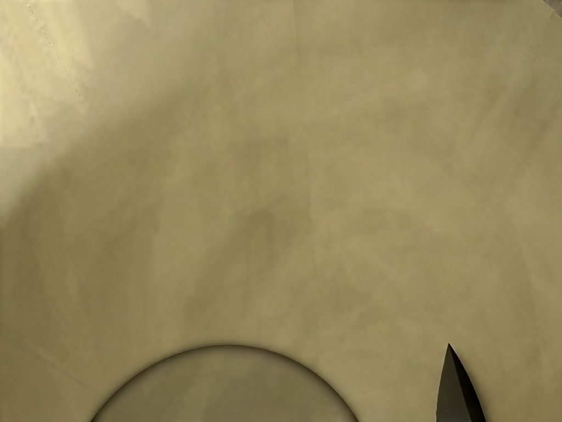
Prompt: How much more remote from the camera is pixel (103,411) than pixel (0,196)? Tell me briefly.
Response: Close to 45 mm.

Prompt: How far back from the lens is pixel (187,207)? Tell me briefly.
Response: Roughly 104 mm.

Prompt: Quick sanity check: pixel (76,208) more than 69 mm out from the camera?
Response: yep

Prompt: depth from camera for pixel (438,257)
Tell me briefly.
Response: The depth is 79 mm.

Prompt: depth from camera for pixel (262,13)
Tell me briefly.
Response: I'd say 76 mm.

